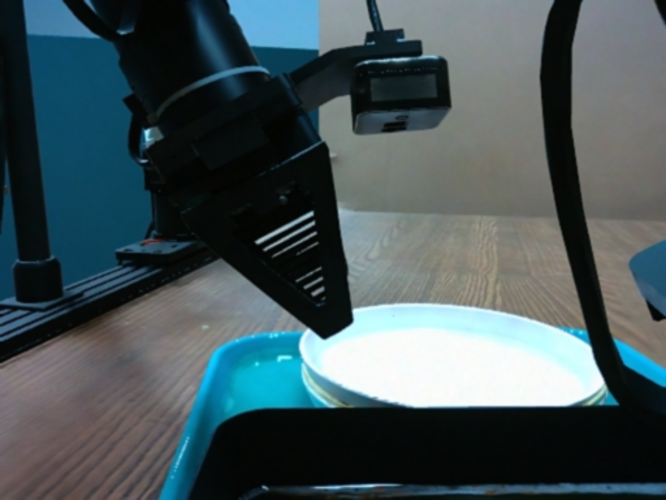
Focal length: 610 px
The estimated depth of the pale yellow plate at (x=333, y=400) from the camera is 0.33m.
From the viewpoint of this photo, pixel (x=569, y=379) is 0.39m away.
The camera's distance to pixel (x=484, y=477) comes out to 0.29m.
The segment joining pixel (x=347, y=160) and the pale yellow plate at (x=333, y=400) has a length of 1.00m.
Relative to the camera, pixel (x=347, y=160) sits at a depth of 1.29m.
The distance of pixel (x=643, y=168) from pixel (x=360, y=143) is about 0.55m.
Between pixel (x=586, y=31) and pixel (x=484, y=477), the distance is 1.07m.
